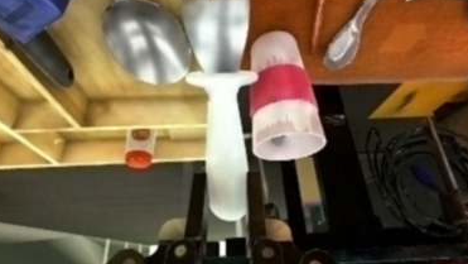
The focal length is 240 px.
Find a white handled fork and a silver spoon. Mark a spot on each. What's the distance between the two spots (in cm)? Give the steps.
White handled fork: pixel (215, 20), depth ≈ 9.5 cm
Silver spoon: pixel (338, 56), depth ≈ 37.4 cm
Difference across the image ≈ 18.9 cm
Depth difference = 37.4 − 9.5 = 27.9 cm
Distance = √(difference across the image² + depth difference²) = √(18.9² + 27.9²) = 33.7 cm
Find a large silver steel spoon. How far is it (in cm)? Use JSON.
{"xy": [126, 37], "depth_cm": 18.8}
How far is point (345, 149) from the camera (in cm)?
50.1
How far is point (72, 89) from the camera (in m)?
0.228
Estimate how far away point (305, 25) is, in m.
0.331
